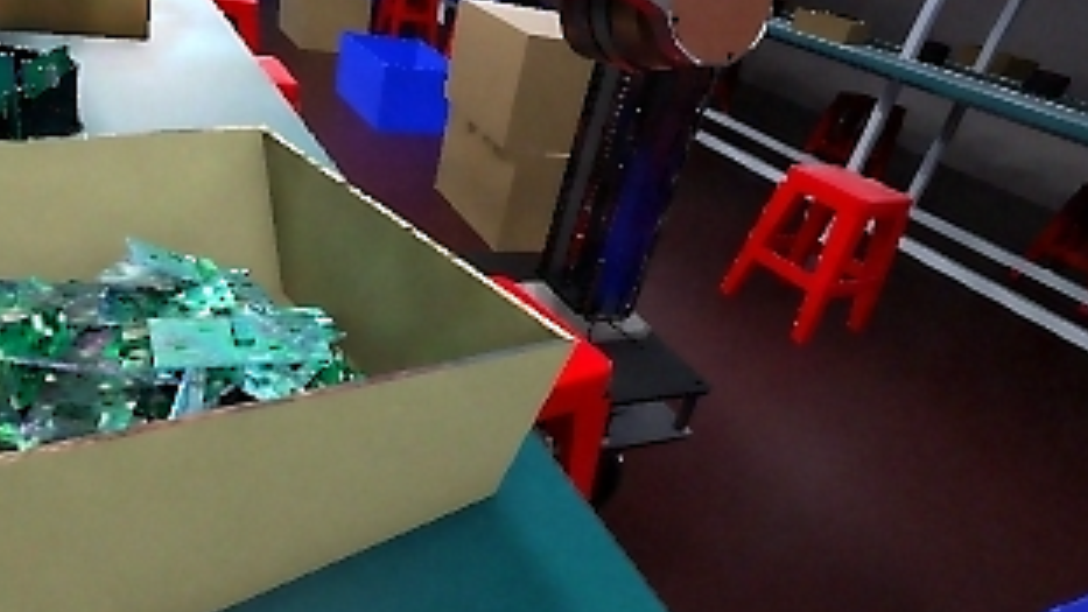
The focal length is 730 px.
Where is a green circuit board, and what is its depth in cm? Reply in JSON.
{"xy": [267, 340], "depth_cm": 25.3}
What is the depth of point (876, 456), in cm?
177.9
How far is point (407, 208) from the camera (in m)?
2.522
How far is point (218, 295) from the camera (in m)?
0.275
